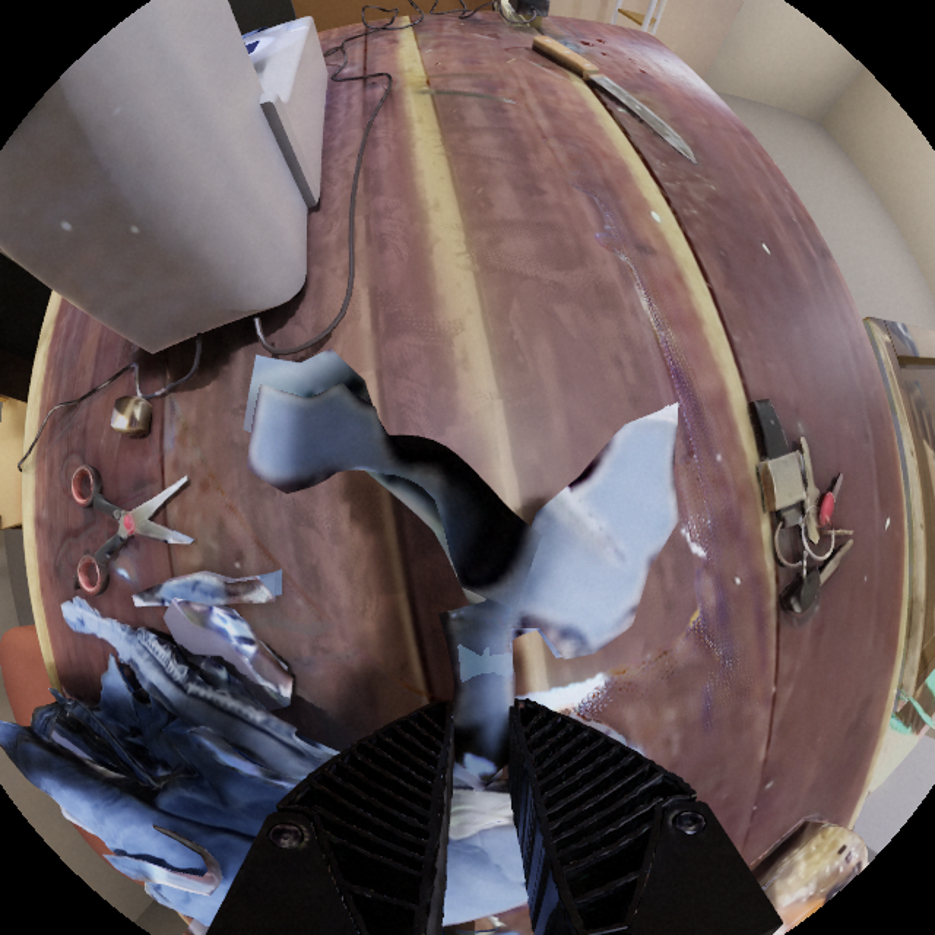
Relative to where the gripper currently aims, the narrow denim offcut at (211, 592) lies 14.4 centimetres left and 0.1 centimetres up.
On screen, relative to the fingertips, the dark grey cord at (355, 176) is higher.
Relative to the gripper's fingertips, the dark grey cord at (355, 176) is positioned 8.1 centimetres left, 27.5 centimetres up and 12.2 centimetres forward.
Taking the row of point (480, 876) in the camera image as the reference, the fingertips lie above it.
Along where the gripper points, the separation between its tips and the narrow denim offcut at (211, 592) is 9.5 centimetres.
